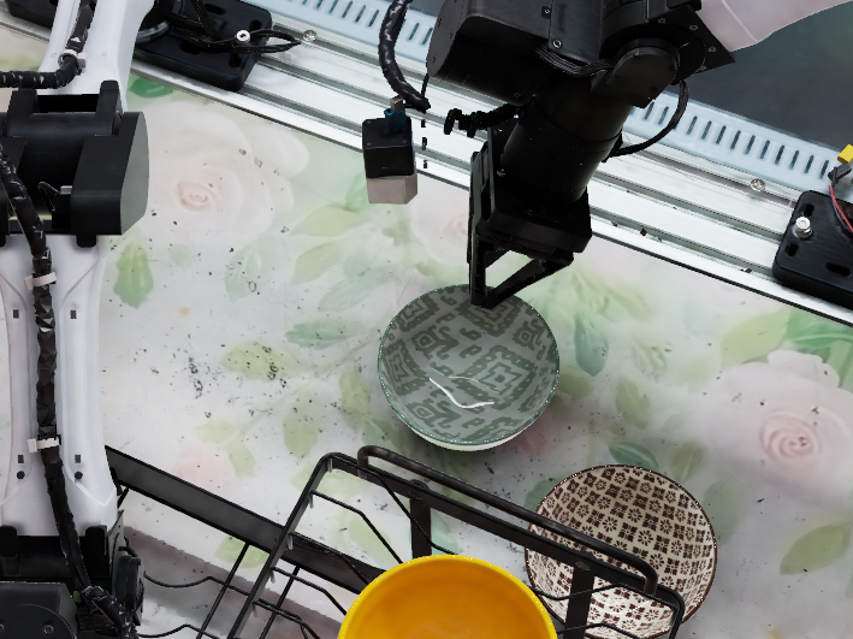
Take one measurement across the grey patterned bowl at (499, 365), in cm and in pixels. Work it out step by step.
Physical span ≈ 11.6 cm
Edges: (407, 303), (529, 425)
Span in the image = √((529 - 407)² + (425 - 303)²) = 173 px
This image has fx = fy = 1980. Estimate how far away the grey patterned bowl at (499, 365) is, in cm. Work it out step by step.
Distance from the camera = focal length · physical span / span in the image = 1980 · 11.6 / 173 = 132.8 cm
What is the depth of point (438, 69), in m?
1.16
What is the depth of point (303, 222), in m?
1.41
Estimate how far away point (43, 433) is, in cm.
112.9
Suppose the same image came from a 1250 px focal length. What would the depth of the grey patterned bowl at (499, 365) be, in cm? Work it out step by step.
Distance from the camera = focal length · physical span / span in the image = 1250 · 11.6 / 173 = 83.8 cm
